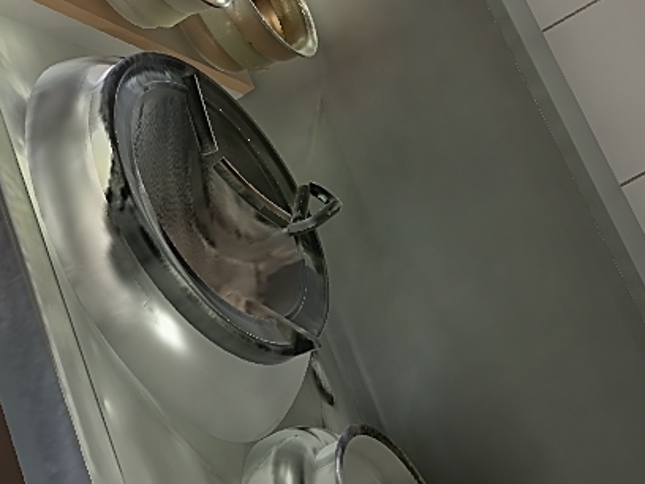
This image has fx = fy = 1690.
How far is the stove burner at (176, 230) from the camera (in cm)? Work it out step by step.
Actual size ~ 53.0 cm
Edges: (31, 91), (309, 357)
Size in the image = sqrt((309 - 31)**2 + (357 - 91)**2) = 385 px
Depth = focal length * actual size / size in the image = 1690 * 53.0 / 385 = 232.6 cm
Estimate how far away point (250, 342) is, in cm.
224.2
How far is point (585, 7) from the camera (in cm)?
284.4
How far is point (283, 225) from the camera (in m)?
2.518
